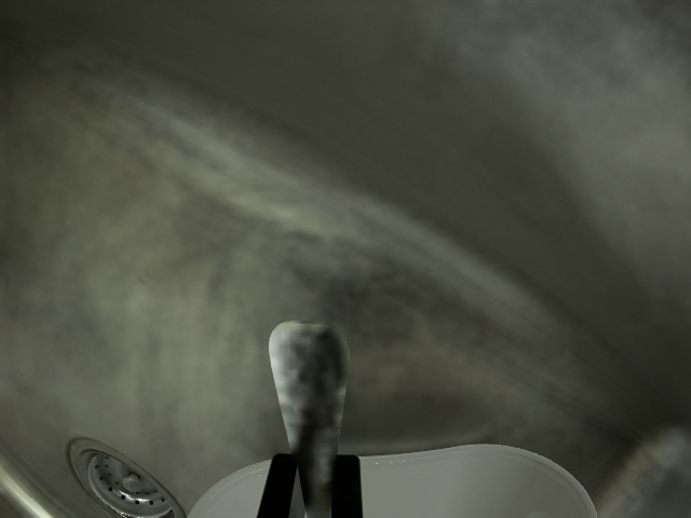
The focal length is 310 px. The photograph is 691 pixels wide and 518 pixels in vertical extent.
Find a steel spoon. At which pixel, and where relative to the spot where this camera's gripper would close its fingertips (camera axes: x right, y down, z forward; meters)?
[311, 360], offset (0.001, -0.040, -0.014)

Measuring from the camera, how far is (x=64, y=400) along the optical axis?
13.5 centimetres

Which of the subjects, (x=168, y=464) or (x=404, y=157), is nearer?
(x=404, y=157)

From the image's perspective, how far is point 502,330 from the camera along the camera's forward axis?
12.0 cm

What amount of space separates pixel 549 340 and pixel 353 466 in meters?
0.10

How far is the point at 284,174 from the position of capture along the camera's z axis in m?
0.10

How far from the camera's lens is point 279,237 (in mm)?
119

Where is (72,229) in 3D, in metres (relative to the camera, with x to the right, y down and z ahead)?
(-0.138, -0.015, 0.117)

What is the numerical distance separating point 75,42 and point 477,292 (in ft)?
0.69

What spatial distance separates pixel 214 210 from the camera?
0.385ft

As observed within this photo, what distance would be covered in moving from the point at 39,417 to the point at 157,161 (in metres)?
0.23

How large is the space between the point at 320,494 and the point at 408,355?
72 mm

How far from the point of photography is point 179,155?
0.11m

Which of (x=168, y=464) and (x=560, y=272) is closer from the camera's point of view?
(x=560, y=272)

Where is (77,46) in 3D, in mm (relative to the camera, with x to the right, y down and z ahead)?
(-125, -99, 84)

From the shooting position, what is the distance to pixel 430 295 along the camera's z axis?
4.69 inches

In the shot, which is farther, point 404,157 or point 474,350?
point 474,350

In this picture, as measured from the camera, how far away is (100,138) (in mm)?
111
